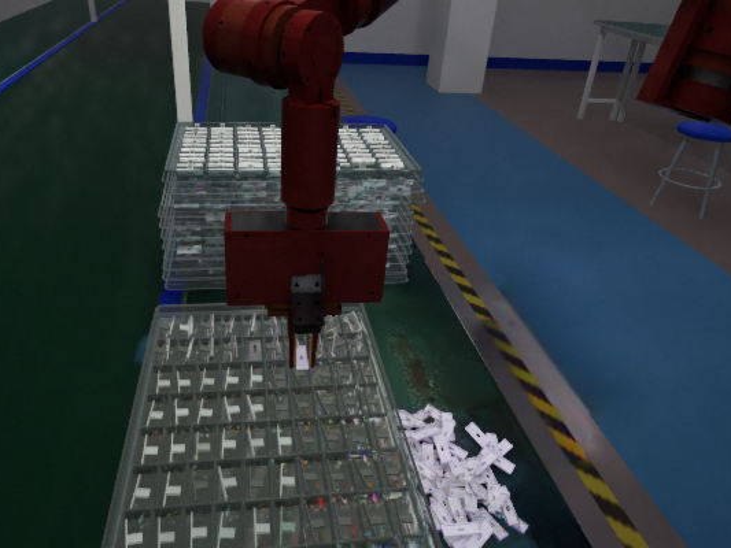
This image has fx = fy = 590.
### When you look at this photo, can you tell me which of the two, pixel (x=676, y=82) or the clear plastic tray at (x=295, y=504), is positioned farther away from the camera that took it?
pixel (x=676, y=82)

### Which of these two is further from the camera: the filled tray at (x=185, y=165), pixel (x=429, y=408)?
filled tray at (x=185, y=165)

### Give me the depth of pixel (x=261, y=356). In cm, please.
62.0

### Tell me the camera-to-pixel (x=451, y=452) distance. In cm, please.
63.9

